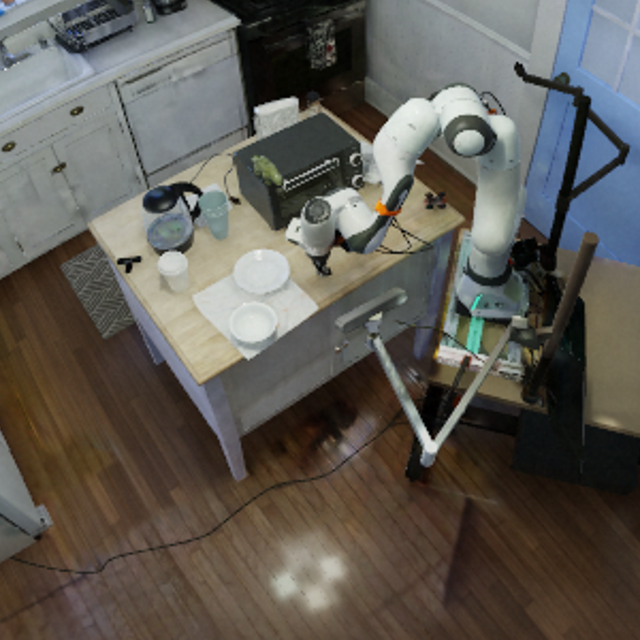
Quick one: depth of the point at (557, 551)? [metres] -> The point at (557, 551) sits 2.34 meters from the camera.
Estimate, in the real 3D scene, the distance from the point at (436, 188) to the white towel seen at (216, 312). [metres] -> A string stretched from the point at (436, 188) to the white towel seen at (216, 312) would measure 1.93 meters.
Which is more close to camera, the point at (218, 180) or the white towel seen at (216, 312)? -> Of the point at (218, 180) and the white towel seen at (216, 312), the camera is closer to the white towel seen at (216, 312).
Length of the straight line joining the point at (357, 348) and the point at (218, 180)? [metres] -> The estimated distance from the point at (218, 180) to the point at (357, 348) is 0.79 meters.
